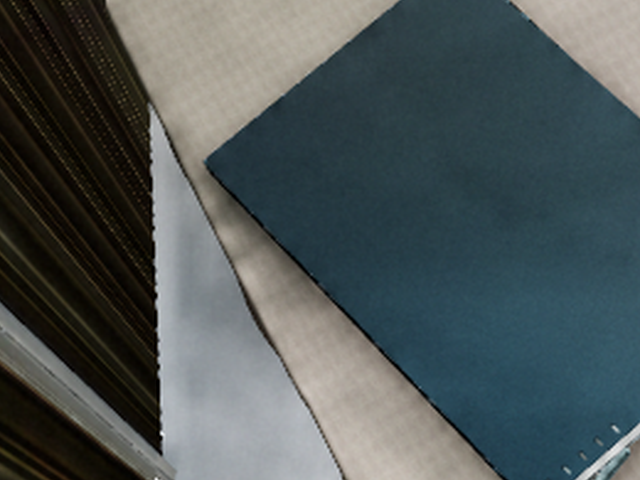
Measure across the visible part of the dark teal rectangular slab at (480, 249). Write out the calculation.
Actual size ~ 20.9 cm
Edge pixels: (376, 349), (629, 108)
Size in the image = sqrt((629 - 376)**2 + (349 - 108)**2) = 349 px
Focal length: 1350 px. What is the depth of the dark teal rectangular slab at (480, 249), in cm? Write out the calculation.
Depth = focal length * actual size / size in the image = 1350 * 20.9 / 349 = 80.8 cm
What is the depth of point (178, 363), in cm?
152.2
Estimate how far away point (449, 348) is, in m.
0.768
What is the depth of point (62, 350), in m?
1.161
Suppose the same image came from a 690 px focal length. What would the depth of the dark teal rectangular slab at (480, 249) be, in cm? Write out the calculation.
Depth = focal length * actual size / size in the image = 690 * 20.9 / 349 = 41.3 cm
